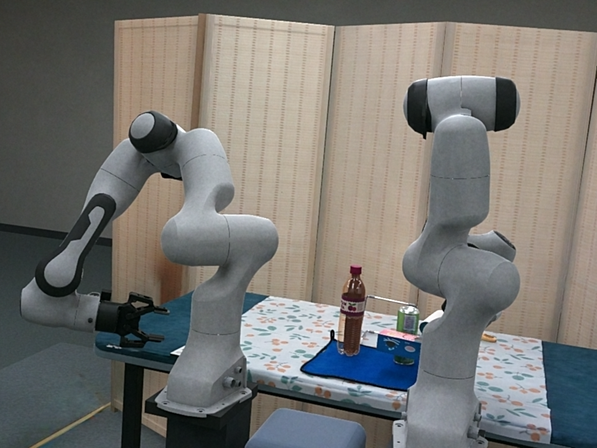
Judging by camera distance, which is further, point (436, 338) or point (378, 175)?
point (378, 175)

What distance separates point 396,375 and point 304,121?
124.7 cm

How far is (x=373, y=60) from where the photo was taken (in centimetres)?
259.0

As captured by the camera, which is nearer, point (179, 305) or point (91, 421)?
point (179, 305)

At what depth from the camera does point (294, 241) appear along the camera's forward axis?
279.7cm

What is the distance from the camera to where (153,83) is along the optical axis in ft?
9.64

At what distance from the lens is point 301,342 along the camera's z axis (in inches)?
79.20

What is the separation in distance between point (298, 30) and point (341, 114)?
13.84 inches

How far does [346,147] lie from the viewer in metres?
2.69

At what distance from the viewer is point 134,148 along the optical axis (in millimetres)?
1717

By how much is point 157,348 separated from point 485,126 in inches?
40.38

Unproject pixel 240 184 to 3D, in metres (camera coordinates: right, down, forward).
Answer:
(-0.223, -0.154, 2.750)

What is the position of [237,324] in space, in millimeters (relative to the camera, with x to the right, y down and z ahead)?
(-131, 216, 1533)

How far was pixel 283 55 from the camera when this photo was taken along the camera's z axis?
270.4 cm

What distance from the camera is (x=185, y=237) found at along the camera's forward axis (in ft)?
4.75

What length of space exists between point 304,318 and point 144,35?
1454 mm

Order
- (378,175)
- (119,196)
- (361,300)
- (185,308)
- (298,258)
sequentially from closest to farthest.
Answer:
(119,196)
(361,300)
(185,308)
(378,175)
(298,258)

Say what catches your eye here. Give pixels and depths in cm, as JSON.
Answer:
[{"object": "drink bottle", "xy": [355, 297], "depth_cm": 187.9}]
